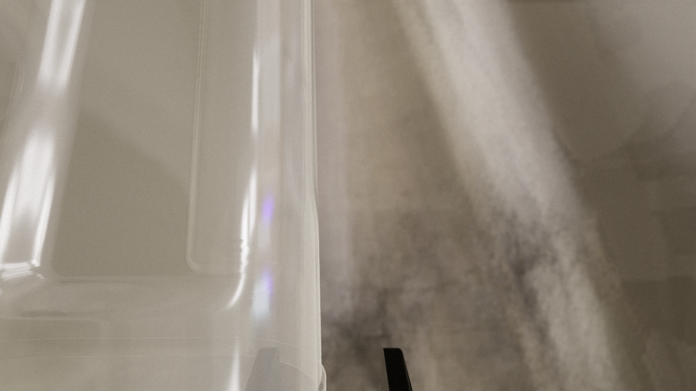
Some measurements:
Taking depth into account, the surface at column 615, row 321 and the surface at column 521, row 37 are 5.0 in apart.
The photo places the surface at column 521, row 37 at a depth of 5.4 in.
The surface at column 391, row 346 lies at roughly 6.0 in from the camera.
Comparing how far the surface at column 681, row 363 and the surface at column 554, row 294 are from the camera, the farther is the surface at column 554, row 294.
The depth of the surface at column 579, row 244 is 5.5 in.
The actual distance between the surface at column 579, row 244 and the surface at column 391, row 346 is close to 3.7 in.
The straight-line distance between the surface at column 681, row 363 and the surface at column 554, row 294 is 1.7 in.
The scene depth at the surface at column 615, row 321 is 5.3 in.
